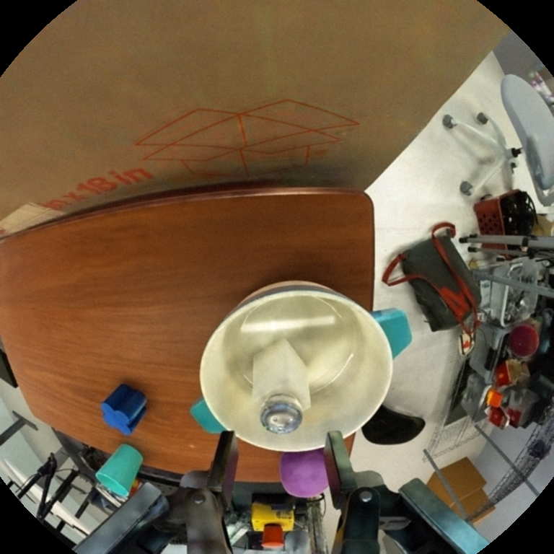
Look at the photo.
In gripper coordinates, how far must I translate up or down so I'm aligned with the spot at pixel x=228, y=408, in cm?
down by 1.9 centimeters
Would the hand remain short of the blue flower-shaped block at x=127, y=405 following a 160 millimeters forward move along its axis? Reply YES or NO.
NO
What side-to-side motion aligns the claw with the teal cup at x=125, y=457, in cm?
left by 19.8 centimeters
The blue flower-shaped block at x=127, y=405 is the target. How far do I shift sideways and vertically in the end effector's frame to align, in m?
left by 0.150 meters, down by 0.051 meters
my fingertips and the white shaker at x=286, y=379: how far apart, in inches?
1.5 inches
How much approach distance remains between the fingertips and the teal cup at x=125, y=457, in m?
0.071 meters
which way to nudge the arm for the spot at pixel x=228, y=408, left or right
left
